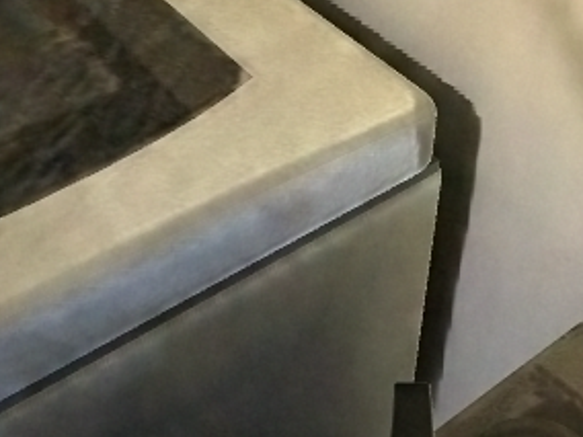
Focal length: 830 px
Query: How far into the scene is point (144, 64), counting from the camera in inches? No need to be exact. Write numbers in words.
Result: eleven inches
Query: How far into the scene is point (93, 325), counting from the camera in inches? No need to be exact. Write numbers in words.
Result: eight inches
Query: How far into the scene is point (259, 159), counting from the camera in inches? No need to be exact. Write numbers in words.
Result: nine inches
